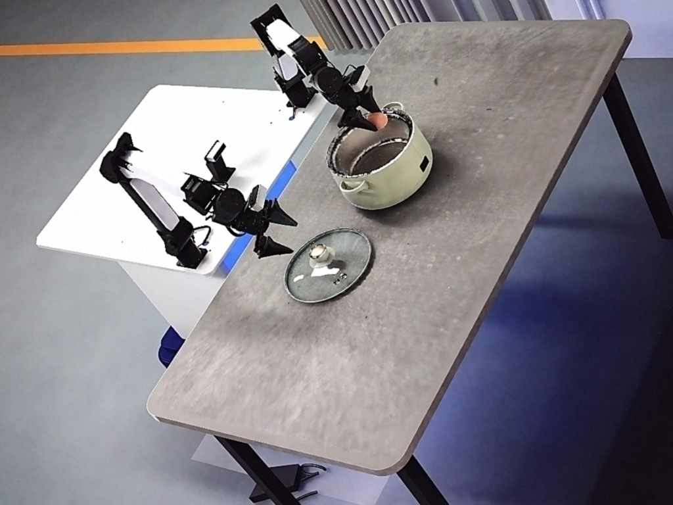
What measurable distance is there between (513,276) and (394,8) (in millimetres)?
1360

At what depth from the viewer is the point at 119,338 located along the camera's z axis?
176.85 inches

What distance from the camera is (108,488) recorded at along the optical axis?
400.4 cm

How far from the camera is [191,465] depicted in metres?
3.902

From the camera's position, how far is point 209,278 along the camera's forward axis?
11.729ft

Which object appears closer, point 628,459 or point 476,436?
point 628,459

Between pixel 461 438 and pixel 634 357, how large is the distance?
52.8cm

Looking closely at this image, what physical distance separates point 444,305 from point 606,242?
112.5 centimetres

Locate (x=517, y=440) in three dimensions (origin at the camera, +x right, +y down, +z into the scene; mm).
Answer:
(493, 513, 3406)

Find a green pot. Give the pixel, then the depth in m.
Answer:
(370,174), 3.000 m

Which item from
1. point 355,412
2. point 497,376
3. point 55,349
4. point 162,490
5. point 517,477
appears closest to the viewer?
point 355,412

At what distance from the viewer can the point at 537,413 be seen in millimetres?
3437

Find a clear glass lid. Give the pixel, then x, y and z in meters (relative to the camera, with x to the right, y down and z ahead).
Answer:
[342, 242], at (0.014, -0.025, 3.045)

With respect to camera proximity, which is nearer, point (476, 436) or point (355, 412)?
point (355, 412)

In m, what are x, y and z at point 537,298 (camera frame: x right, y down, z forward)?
(0.599, 0.136, 3.720)

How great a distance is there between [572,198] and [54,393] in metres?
1.942

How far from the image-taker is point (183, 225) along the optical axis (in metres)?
3.192

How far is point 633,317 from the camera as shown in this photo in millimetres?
3510

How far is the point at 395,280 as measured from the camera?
2.911 meters
